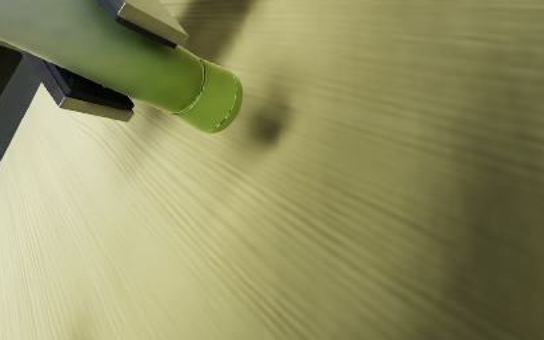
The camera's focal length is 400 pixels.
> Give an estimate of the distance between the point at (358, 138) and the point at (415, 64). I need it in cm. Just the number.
3.3
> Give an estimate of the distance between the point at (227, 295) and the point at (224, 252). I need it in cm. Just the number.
1.9
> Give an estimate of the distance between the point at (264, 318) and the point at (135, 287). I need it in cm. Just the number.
10.0
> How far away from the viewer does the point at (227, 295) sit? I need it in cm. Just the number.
17.2
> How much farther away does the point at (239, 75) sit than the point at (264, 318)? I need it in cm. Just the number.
6.7
